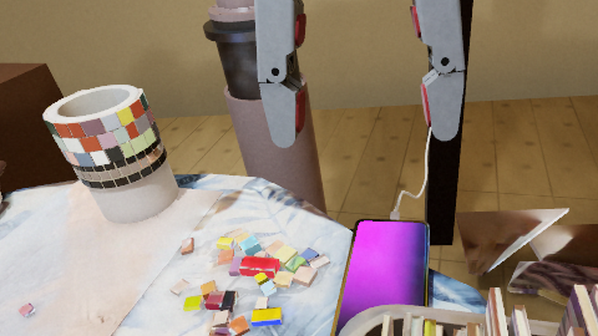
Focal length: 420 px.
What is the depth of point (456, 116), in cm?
31.0
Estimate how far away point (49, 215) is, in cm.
55.1
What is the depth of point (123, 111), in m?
0.453
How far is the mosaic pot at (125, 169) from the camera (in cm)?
49.9
